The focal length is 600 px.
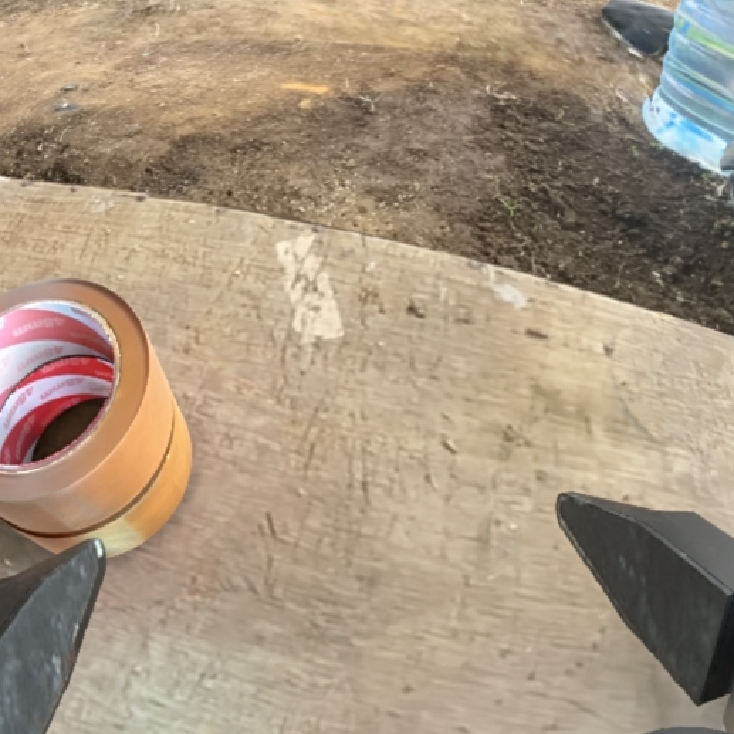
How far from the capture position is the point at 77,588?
96 millimetres

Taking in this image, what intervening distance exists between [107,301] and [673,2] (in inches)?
67.99

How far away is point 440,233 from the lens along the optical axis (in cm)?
73.5

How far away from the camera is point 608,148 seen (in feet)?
2.91

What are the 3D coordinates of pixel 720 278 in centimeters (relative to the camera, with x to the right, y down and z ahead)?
(51.0, -13.0, 76.0)

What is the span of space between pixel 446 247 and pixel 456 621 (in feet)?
1.76

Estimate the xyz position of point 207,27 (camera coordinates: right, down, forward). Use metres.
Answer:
(-0.282, -0.651, 0.990)

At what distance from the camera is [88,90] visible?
2.819 ft

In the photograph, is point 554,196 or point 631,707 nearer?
point 631,707

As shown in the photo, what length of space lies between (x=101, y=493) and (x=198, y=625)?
0.08 meters

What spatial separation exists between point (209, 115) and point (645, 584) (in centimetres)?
88.1

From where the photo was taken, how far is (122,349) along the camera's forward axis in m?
0.22

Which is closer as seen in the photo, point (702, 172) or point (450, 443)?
point (450, 443)

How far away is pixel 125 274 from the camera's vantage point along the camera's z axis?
1.133 feet

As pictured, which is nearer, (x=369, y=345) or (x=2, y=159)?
(x=369, y=345)

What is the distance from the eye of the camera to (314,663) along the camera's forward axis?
24.4cm

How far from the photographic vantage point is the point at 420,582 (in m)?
0.27
